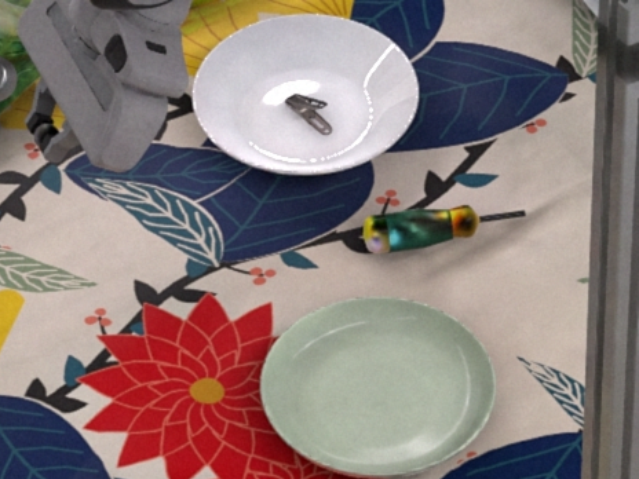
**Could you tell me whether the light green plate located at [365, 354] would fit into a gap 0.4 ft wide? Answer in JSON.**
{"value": false}

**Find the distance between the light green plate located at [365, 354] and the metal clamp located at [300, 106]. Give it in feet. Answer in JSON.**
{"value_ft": 0.9}

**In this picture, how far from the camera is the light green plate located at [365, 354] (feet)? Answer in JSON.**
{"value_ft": 10.8}

